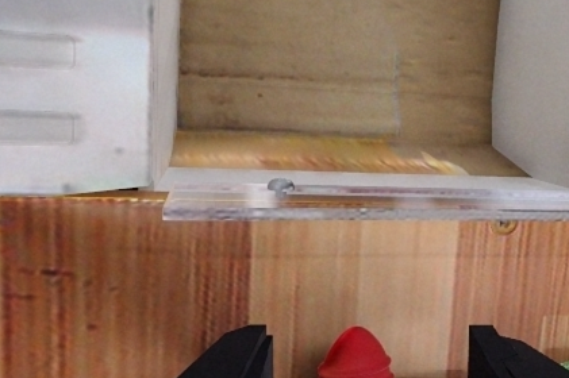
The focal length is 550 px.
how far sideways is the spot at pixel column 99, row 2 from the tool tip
left 65 millimetres
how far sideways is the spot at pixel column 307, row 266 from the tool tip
left 17 millimetres
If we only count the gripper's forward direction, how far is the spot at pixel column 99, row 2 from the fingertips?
about 5 millimetres
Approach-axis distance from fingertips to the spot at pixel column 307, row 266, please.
about 18 millimetres
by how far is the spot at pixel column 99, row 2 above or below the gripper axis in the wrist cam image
up 90 millimetres
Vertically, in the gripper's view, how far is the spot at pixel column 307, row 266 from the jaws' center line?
up 21 millimetres
